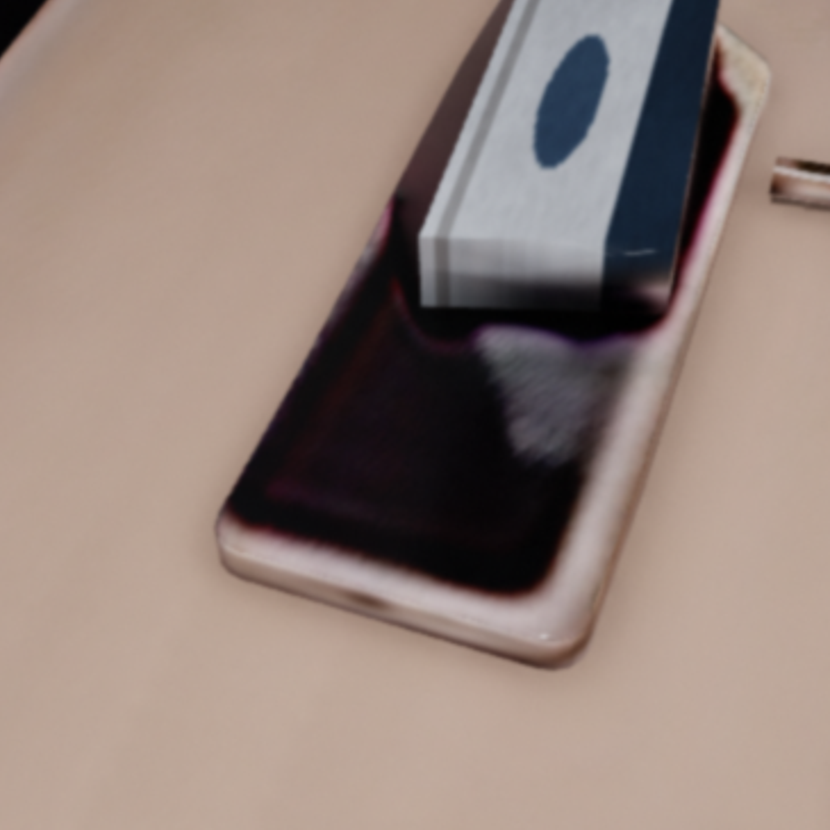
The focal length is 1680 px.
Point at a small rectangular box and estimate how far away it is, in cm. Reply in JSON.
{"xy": [560, 114], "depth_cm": 38.1}
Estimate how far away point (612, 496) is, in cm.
32.8
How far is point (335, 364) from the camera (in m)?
0.357
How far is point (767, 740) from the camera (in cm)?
29.9
